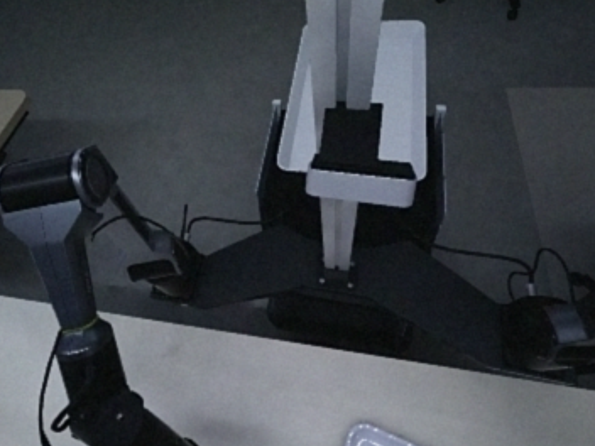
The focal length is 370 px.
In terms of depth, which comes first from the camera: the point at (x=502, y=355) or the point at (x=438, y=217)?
point at (x=502, y=355)
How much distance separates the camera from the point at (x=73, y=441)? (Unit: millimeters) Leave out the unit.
673
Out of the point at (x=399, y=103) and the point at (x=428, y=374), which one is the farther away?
point at (x=399, y=103)
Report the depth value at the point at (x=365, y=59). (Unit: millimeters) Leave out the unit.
222
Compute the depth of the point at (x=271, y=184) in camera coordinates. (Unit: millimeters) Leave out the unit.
852
